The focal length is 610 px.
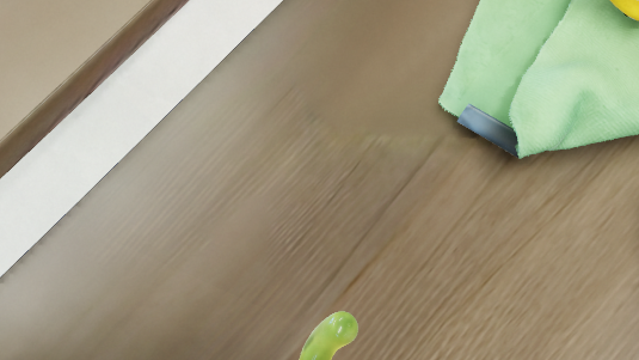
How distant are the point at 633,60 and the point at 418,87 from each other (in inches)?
4.63

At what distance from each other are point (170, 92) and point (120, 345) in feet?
3.367

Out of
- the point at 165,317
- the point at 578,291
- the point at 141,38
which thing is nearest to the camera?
the point at 141,38

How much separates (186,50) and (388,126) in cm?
106.5

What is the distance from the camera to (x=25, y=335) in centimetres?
35.5

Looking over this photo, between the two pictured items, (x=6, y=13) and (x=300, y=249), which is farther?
(x=300, y=249)

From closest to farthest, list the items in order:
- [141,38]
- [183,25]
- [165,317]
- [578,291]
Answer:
[141,38], [578,291], [165,317], [183,25]

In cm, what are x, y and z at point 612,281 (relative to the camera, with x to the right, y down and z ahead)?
(14.4, 5.0, 31.0)

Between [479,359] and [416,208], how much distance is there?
85mm

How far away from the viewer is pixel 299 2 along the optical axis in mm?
423

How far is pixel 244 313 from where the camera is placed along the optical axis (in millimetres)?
337

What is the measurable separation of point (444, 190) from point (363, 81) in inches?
3.51

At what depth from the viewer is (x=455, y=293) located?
1.053 ft

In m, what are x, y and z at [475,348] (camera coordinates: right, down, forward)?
(0.077, 0.083, 0.308)

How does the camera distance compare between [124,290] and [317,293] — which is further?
[124,290]

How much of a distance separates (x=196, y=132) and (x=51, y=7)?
0.431 ft

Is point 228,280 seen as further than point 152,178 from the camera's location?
No

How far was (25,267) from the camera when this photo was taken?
374 millimetres

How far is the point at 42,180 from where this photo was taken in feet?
4.165

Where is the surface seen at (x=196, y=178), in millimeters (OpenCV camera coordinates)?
(-77, -1, 378)

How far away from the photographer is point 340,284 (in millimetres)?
334

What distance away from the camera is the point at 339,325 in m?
0.132

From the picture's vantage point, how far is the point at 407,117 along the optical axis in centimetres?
36.9
